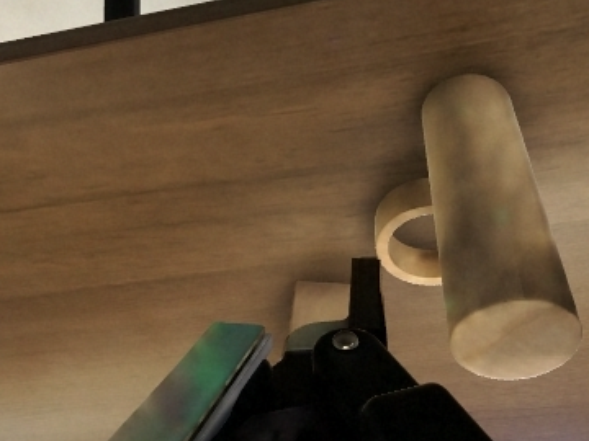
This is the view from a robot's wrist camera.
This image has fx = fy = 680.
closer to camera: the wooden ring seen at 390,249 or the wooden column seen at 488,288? The wooden column is closest.
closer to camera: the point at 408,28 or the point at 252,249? The point at 408,28 is closest.
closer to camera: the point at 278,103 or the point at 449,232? The point at 449,232 is closest.
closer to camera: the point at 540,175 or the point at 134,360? The point at 540,175 is closest.
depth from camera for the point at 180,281 That's 0.286 meters.
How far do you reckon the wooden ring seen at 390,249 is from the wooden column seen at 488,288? Close to 0.103 meters.
